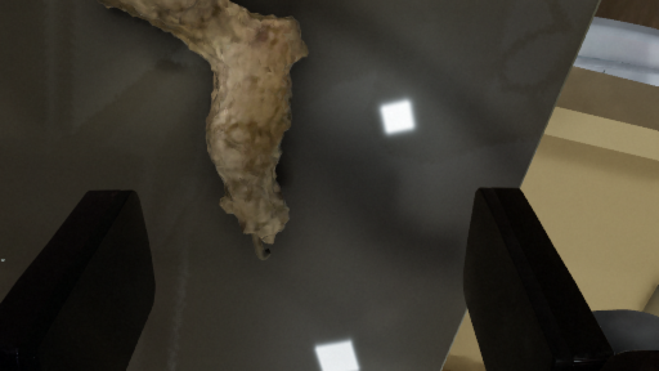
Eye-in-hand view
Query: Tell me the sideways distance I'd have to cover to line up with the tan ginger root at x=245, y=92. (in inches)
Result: 0.7 in left
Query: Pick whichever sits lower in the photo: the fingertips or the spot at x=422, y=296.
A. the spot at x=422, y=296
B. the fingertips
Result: A
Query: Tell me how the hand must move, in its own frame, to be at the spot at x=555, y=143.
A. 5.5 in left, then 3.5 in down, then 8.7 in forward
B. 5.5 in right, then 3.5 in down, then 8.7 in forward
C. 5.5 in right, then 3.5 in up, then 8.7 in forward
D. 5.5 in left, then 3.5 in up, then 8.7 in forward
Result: B
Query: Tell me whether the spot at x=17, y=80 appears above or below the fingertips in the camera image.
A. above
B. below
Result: A
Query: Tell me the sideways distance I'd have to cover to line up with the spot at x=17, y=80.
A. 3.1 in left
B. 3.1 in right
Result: A
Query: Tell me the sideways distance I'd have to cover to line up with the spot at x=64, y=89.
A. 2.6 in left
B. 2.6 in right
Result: A
